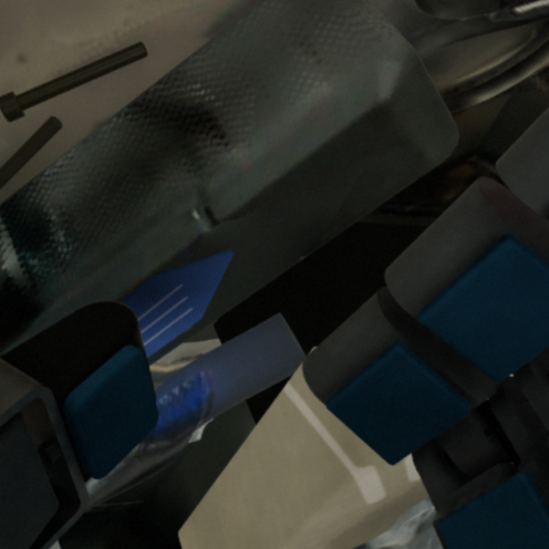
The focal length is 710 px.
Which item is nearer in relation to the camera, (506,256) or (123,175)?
(506,256)

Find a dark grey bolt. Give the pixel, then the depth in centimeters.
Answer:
(135,52), 25.7 centimeters

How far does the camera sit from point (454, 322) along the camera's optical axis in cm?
12.4

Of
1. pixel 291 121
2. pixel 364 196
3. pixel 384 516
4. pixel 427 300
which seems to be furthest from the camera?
pixel 364 196

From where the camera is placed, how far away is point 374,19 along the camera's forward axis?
237mm

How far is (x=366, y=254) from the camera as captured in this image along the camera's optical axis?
381mm

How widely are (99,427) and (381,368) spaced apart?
53 mm

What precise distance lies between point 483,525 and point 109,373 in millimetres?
74

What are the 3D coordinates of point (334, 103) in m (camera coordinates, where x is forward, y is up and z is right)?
(0.234, 0.057, 0.020)

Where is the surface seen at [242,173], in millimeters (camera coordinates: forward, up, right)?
(242, 35, -11)

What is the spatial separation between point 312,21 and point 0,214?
0.482ft

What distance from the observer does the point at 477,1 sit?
11.88 inches

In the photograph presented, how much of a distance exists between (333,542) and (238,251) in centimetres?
11.0

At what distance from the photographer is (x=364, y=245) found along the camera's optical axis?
15.21 inches

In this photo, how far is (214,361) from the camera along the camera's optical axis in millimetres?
290

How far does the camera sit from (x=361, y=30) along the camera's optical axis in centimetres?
23.5

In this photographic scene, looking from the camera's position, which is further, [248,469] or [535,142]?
[248,469]

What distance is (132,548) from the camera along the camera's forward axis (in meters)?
0.570
